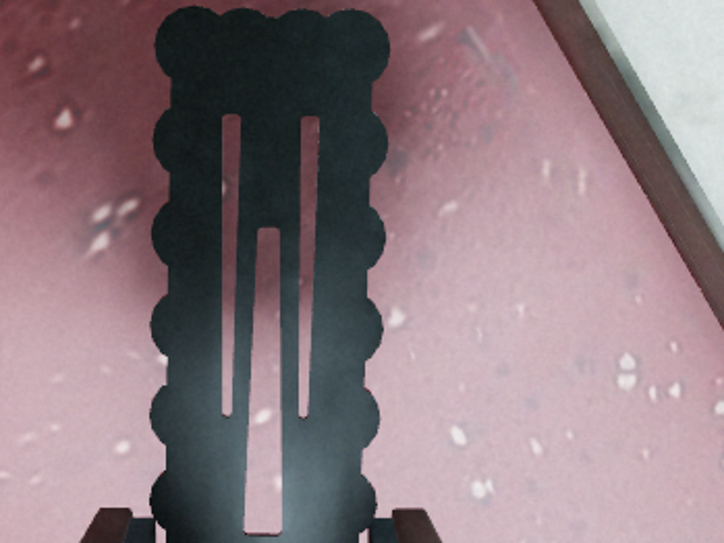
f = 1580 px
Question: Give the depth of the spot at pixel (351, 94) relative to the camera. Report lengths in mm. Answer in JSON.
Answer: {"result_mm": 185}

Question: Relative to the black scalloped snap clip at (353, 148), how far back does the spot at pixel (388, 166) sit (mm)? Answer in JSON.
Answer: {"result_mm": 85}

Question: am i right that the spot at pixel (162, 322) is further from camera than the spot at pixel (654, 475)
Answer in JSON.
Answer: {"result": false}

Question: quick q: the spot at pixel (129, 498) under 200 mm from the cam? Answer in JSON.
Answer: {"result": false}

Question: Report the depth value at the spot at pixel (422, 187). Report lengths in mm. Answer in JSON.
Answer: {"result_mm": 271}

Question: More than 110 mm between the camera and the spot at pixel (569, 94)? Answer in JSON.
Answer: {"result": true}

